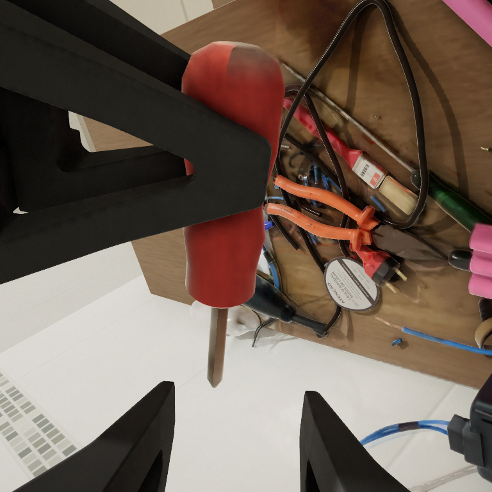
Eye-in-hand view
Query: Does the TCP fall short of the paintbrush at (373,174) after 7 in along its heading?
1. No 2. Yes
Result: 2
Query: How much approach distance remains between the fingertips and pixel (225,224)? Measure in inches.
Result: 0.6 in.
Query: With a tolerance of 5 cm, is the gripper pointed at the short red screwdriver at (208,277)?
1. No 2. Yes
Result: 2
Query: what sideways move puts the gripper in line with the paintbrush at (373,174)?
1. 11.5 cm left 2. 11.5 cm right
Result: 2
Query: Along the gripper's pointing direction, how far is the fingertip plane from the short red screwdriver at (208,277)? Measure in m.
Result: 0.017 m.
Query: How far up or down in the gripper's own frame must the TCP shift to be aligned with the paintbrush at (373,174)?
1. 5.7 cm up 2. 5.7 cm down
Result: 2
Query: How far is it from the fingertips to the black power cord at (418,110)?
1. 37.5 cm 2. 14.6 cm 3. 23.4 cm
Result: 1
